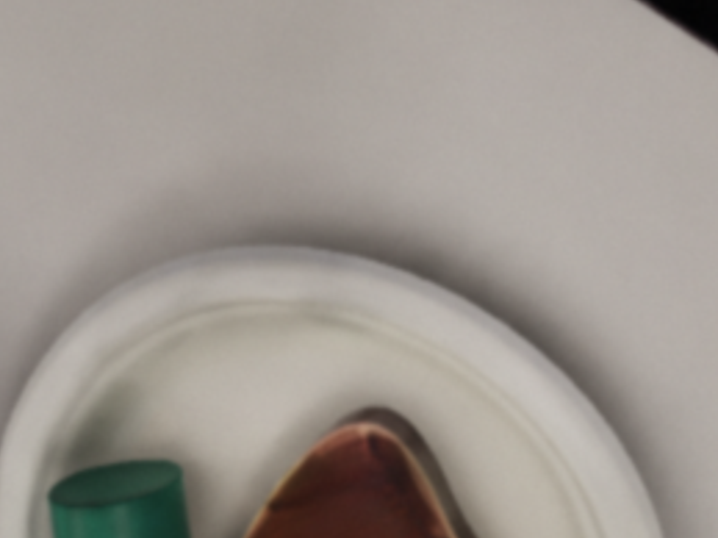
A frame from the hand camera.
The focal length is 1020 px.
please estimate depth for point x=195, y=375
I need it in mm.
about 234 mm
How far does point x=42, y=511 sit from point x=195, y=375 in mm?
about 48 mm
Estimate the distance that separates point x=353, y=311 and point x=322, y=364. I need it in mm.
about 25 mm
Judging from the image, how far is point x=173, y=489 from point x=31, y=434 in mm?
about 35 mm
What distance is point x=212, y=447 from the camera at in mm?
about 238 mm
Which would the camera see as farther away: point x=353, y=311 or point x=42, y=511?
point x=42, y=511
